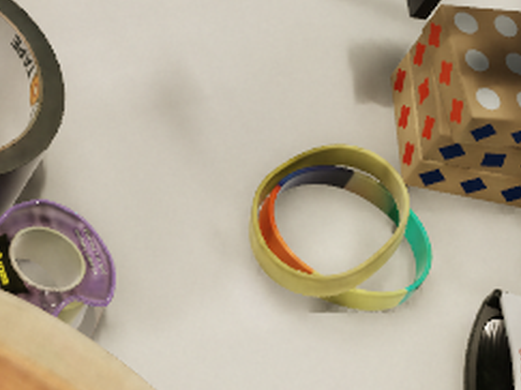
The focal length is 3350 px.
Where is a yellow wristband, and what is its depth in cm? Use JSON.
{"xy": [320, 157], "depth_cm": 132.7}
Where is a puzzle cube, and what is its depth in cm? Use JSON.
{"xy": [481, 91], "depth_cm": 132.3}
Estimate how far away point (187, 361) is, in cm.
125.9
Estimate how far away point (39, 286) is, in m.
1.219
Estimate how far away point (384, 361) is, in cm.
129.9
